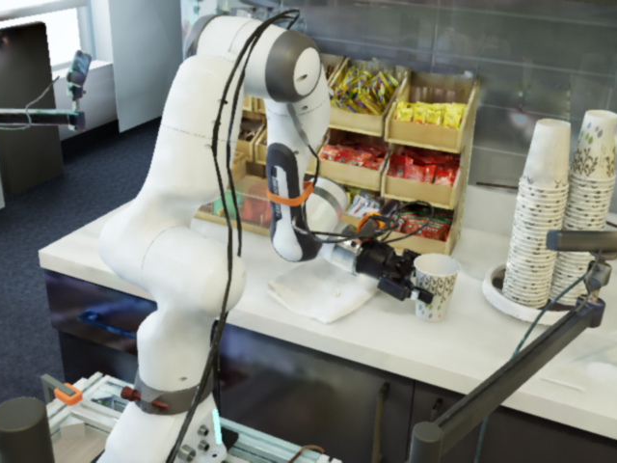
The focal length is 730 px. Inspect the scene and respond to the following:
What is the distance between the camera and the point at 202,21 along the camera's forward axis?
1094mm

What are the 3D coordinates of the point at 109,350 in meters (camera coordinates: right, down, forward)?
(-0.454, 0.272, 1.685)

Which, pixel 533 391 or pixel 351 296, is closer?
pixel 533 391

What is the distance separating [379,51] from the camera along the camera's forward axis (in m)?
1.747

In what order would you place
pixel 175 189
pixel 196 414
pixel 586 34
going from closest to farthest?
pixel 175 189
pixel 196 414
pixel 586 34

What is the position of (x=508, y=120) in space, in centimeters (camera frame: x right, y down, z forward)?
(46.1, -25.6, 167.3)

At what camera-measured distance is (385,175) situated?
1.610 meters

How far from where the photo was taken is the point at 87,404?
1.311 m

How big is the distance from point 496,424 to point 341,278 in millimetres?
444

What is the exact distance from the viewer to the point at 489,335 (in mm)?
1376

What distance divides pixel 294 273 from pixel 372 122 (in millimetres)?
374

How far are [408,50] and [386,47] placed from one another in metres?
0.056

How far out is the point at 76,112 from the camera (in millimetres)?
1523

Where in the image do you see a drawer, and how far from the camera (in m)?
(111, 312), 1.607 m

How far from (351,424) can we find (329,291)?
26.8cm

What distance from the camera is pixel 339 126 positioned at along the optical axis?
1638mm

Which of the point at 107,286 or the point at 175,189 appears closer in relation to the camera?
the point at 175,189

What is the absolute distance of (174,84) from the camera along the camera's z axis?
3.333 ft
